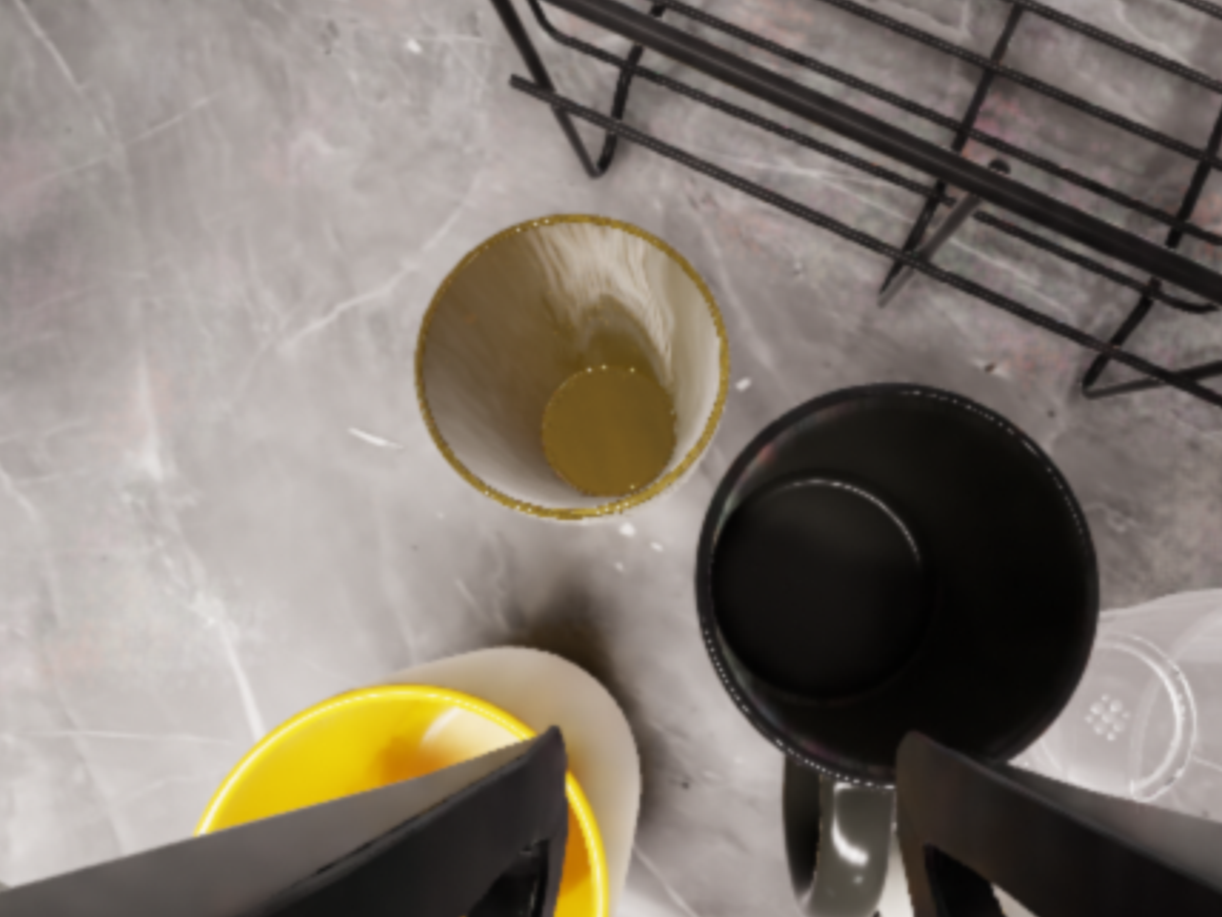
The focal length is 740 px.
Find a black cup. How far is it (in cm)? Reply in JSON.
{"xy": [915, 501], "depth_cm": 22.6}
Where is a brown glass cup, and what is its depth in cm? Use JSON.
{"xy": [555, 409], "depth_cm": 24.7}
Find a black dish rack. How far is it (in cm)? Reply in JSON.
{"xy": [652, 32], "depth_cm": 13.9}
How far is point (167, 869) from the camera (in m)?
0.039
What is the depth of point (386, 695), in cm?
14.3
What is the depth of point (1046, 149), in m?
0.266
